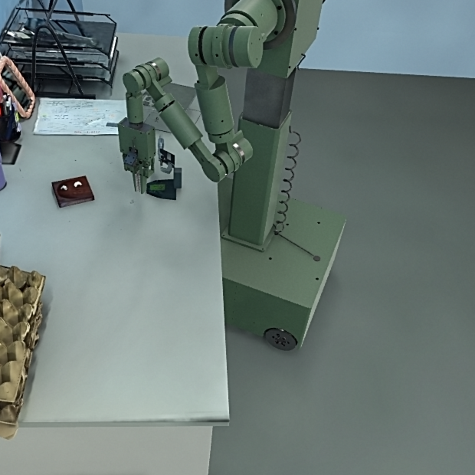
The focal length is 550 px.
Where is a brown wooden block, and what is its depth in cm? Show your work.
Pixel: (62, 199)
Endpoints: (55, 195), (90, 187)
Size in the image = sqrt((90 - 55)^2 + (195 - 187)^2) = 36 px
Real size: about 10.2 cm
Distance = focal length * real size / size in the image = 550 * 10.2 / 36 = 155.8 cm
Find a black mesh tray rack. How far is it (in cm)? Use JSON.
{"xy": [88, 45], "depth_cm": 194.0}
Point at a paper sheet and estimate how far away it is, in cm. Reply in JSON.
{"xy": [55, 115], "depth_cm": 190.8}
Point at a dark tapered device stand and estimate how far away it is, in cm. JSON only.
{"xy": [159, 185], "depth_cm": 169.2}
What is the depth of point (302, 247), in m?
2.13
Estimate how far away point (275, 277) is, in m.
2.02
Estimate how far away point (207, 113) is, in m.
1.34
